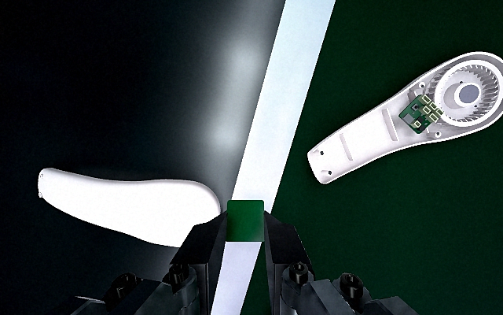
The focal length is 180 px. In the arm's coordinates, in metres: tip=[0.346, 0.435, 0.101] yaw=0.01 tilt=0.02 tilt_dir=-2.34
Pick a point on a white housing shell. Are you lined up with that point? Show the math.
White housing shell: pixel (96, 202)
Spot straight below the gripper: (248, 187)
Offset right in the image ≈ -0.126 m
Offset up in the image ≈ -0.004 m
Image right, in the arm's axes = (cos(yaw), sin(yaw)) = (cos(0.01), sin(0.01)) = (1.000, 0.010)
Image up, in the arm's axes = (-sin(yaw), cos(yaw)) = (-0.010, 1.000)
Move = offset right · image right + offset up · image up = -0.126 · (1.000, 0.010) + (-0.004) · (-0.010, 1.000) = (-0.126, -0.005) m
Target = tip + move = (0.346, 0.435) + (-0.126, -0.005) = (0.220, 0.430) m
Distance to move = √((-0.126)² + (-0.005)²) = 0.126 m
Lined up (within 0.02 m)? 0.126 ≥ 0.02, so no
